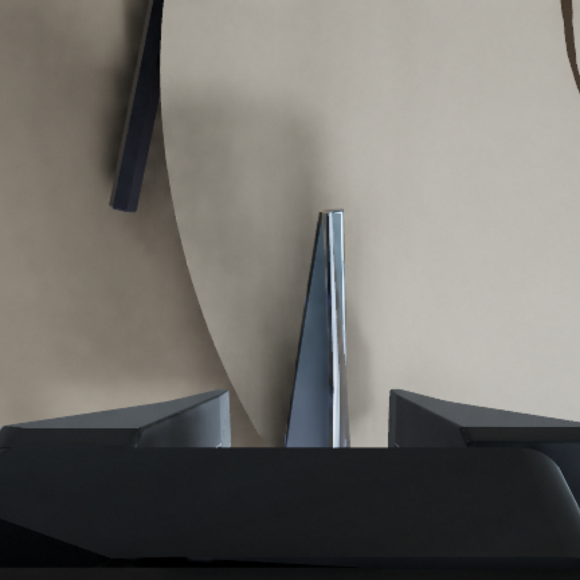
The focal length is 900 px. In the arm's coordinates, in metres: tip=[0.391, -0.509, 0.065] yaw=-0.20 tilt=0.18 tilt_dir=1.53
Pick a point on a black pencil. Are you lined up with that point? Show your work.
Black pencil: at (142, 112)
Spot straight below the gripper: (310, 411)
Offset right in the image ≈ -0.042 m
Offset up in the image ≈ 0.065 m
Image right, in the arm's axes = (cos(yaw), sin(yaw)) = (cos(-0.20), sin(-0.20)) = (0.980, -0.199)
Image up, in the arm's axes = (-sin(yaw), cos(yaw)) = (0.199, 0.980)
Move = offset right × image right + offset up × image up = -0.042 × (0.980, -0.199) + 0.065 × (0.199, 0.980) = (-0.028, 0.072) m
Target = tip + move = (0.391, -0.509) + (-0.028, 0.072) = (0.363, -0.437) m
Length of the move = √((-0.028)² + 0.072²) = 0.077 m
Lined up (within 0.02 m)? 0.077 ≥ 0.02, so no
